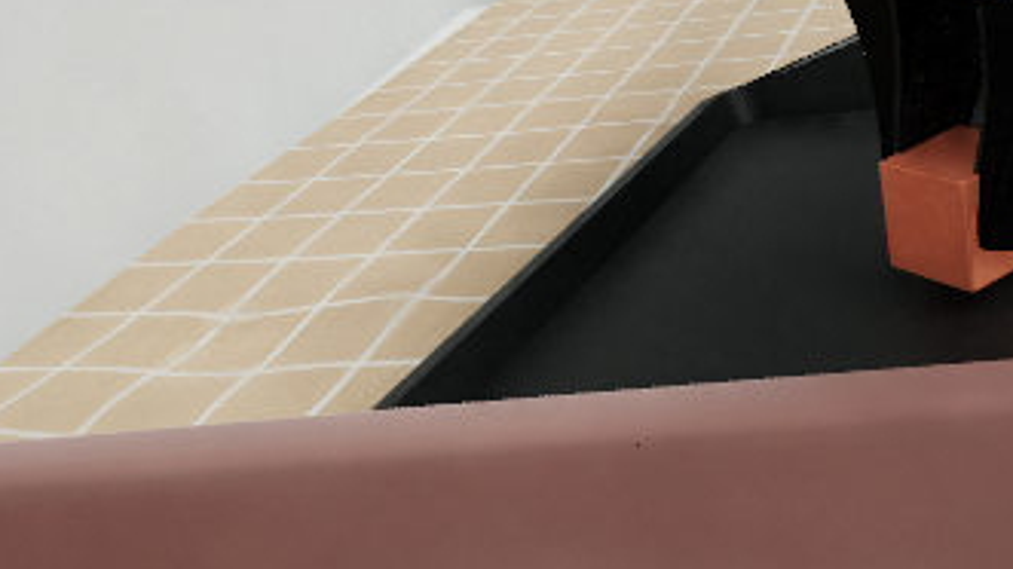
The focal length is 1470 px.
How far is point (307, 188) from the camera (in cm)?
66.1
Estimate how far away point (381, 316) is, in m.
0.51
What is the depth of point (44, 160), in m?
0.56
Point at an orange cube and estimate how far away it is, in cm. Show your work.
Position in the image: (928, 249)
Opposite edges: (922, 144), (991, 282)
Size in the image = √((991 - 922)² + (282 - 144)²) = 154 px
Actual size ≈ 4.7 cm
Distance = focal length · actual size / size in the image = 1470 · 4.7 / 154 = 44.9 cm
